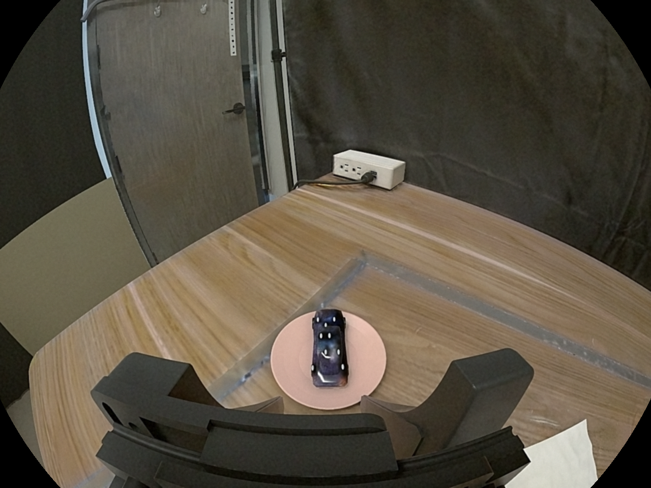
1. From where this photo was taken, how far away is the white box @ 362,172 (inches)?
18.9 inches
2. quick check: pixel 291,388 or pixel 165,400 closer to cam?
pixel 165,400
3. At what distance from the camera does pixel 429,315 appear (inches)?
9.1 inches
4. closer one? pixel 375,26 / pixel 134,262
pixel 375,26
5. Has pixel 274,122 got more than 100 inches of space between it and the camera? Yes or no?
no
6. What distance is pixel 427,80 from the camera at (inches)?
13.9 inches
